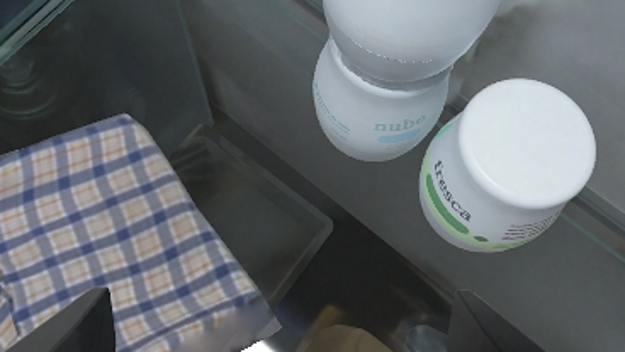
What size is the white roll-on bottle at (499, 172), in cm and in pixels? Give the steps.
Real span: about 6.8 cm
Opposite edges: (443, 229), (572, 100)
Span in pixels = sqrt((572 - 443)^2 + (229 - 100)^2) = 182 px
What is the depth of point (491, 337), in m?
0.096
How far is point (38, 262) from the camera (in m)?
0.282
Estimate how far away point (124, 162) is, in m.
0.296
